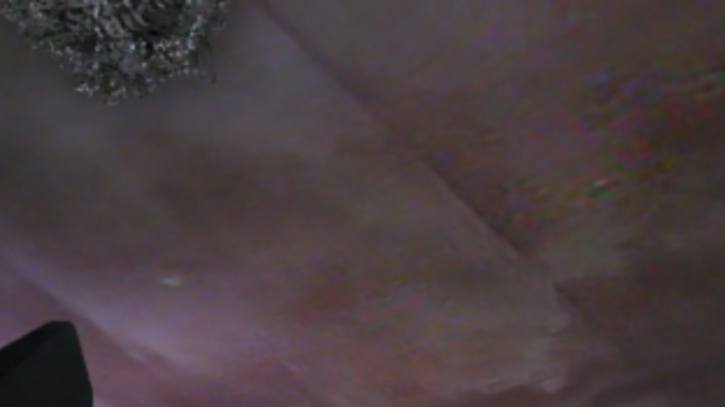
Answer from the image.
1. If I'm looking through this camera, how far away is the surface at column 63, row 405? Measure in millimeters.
114 millimeters
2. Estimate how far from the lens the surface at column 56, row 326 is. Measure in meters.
0.113 meters
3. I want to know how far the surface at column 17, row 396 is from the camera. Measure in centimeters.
10.1 centimeters
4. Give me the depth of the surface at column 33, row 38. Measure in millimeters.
216 millimeters
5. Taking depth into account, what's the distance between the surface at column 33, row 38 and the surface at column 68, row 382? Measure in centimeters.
12.4 centimeters
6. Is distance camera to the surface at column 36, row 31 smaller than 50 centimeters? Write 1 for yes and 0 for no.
1
